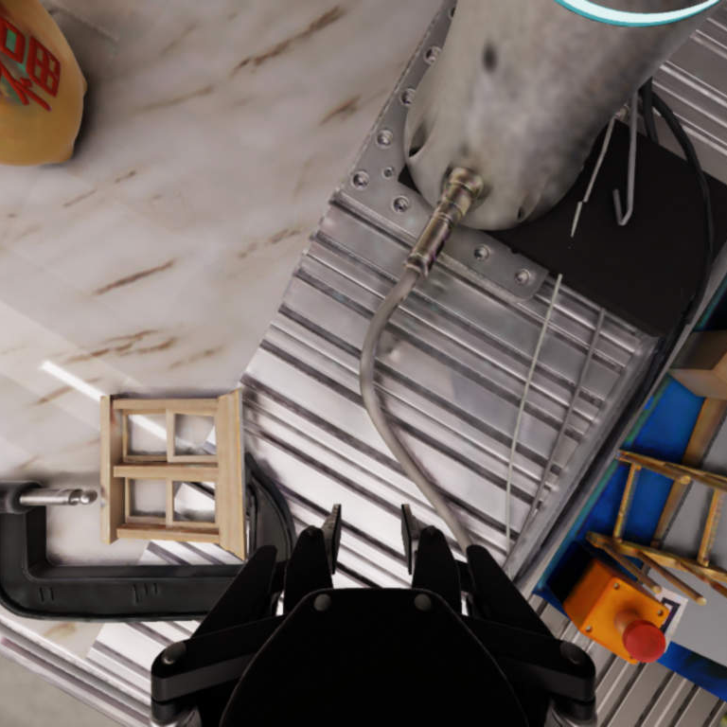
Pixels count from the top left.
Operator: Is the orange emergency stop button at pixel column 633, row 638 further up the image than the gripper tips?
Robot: No.
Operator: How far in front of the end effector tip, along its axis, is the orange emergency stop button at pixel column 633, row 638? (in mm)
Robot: I'd say 115mm.
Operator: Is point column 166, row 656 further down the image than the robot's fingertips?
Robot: Yes.
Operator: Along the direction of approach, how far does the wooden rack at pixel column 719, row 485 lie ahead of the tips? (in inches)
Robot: 4.9in more.
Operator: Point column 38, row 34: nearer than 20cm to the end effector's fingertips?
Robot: no
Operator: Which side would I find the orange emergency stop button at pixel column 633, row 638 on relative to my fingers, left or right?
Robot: The answer is right.
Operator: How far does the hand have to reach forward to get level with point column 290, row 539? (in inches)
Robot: Something like 3.8in.
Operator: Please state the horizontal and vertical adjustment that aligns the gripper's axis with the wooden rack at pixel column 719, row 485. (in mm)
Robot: You'd move 371mm right and 31mm down.
